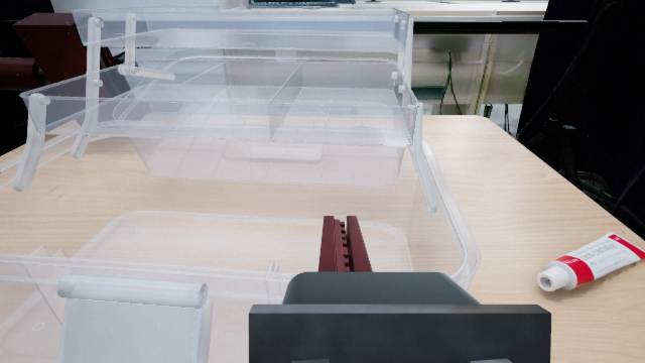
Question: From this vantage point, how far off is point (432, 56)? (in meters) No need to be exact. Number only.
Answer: 1.48

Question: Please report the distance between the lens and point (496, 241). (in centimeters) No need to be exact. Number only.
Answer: 32

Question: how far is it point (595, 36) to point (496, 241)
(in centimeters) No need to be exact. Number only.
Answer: 118

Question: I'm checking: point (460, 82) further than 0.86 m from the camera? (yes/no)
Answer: yes

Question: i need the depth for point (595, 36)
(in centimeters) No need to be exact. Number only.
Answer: 108

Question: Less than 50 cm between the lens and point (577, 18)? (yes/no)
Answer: no

